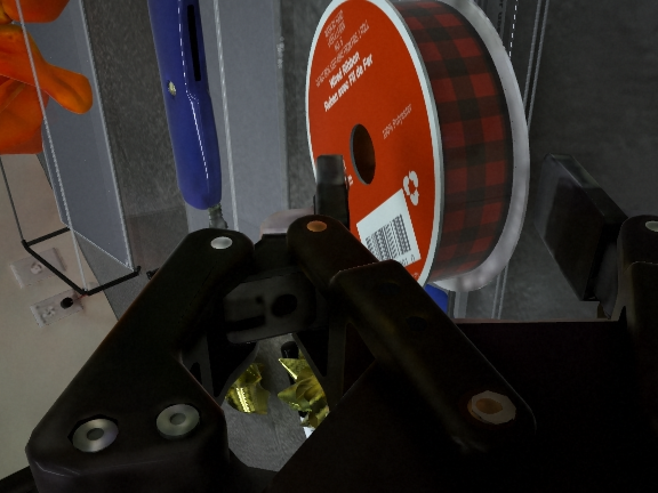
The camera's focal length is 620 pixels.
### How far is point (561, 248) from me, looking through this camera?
Its depth is about 6.1 inches.

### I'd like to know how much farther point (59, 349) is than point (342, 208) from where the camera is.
Around 59.4 inches deeper.

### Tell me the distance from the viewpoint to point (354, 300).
Around 3.8 inches.

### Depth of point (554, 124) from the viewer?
8.2 inches from the camera.

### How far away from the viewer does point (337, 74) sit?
I'd say 8.1 inches.

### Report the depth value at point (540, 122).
It's about 8.3 inches away.

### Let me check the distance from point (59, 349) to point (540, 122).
About 65.5 inches.

